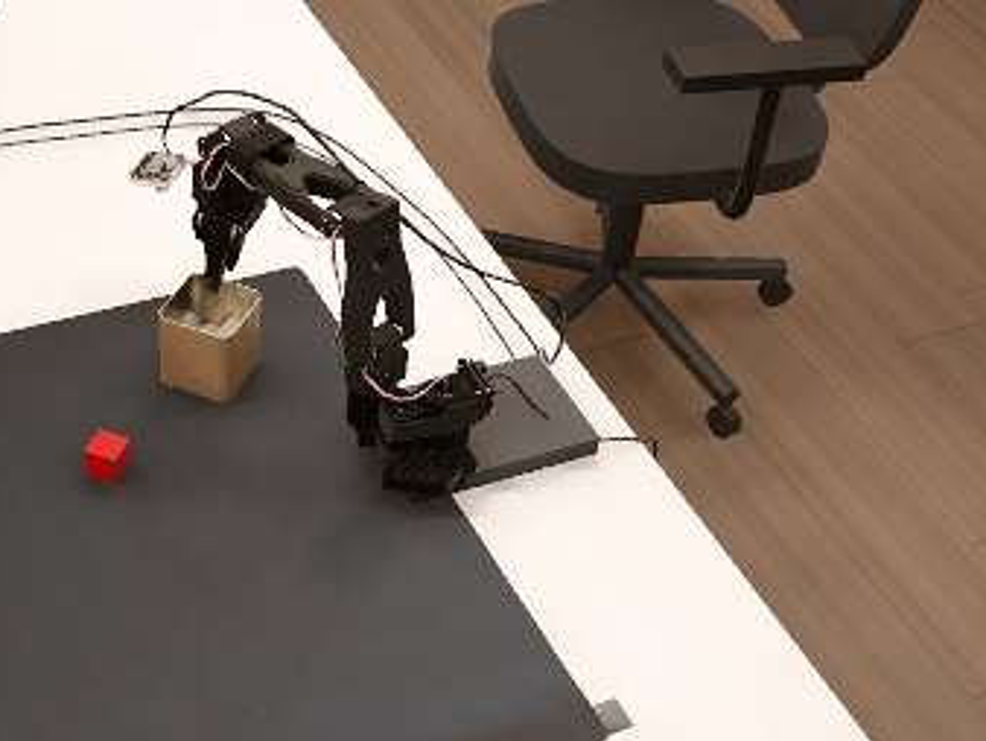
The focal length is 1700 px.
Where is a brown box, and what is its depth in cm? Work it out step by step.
Pixel: (191, 360)
Edge pixels: (160, 338), (258, 338)
Size in pixels = 258 - 160 = 98 px
Physical size ~ 9.4 cm
Distance = focal length * physical size / size in pixels = 1700 * 9.4 / 98 = 163.1 cm
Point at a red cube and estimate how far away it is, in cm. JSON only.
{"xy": [115, 459], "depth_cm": 148.3}
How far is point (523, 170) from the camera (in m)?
3.188
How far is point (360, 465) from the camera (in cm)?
154.5
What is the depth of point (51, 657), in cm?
135.9
